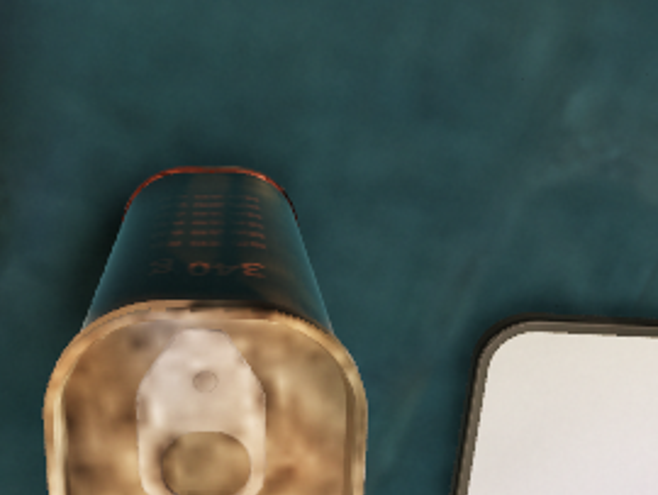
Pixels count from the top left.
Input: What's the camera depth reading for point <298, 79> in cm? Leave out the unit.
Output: 20.5
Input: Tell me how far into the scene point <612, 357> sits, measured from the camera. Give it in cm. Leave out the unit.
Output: 23.7
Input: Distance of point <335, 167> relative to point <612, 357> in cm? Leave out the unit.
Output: 8.8
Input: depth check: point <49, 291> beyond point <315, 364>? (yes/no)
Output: Yes
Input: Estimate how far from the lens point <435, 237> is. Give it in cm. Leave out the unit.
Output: 22.4
